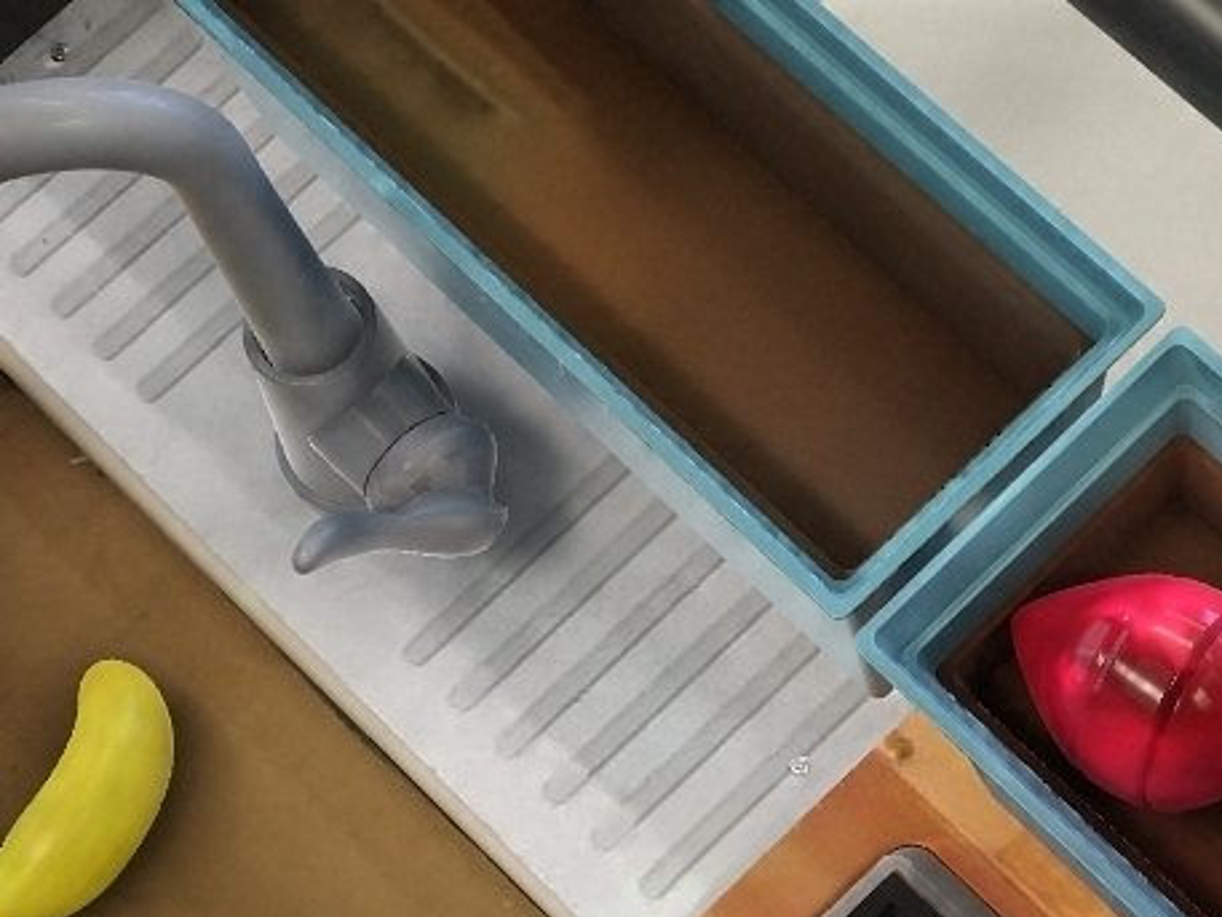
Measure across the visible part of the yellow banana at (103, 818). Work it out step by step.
Real span ≈ 3.3 cm
Endpoints: (40, 788), (144, 838)
Span in pixels = √((144 − 40)² + (838 − 788)²) = 115 px
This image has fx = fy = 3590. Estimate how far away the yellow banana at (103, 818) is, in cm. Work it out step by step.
Distance from the camera = focal length × real span ÷ span in pixels = 3590 × 3.3 ÷ 115 = 103.0 cm
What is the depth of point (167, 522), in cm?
104.4
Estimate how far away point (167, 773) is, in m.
1.026
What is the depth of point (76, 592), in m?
1.073
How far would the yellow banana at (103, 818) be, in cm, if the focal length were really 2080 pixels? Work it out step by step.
Distance from the camera = focal length × real span ÷ span in pixels = 2080 × 3.3 ÷ 115 = 59.7 cm
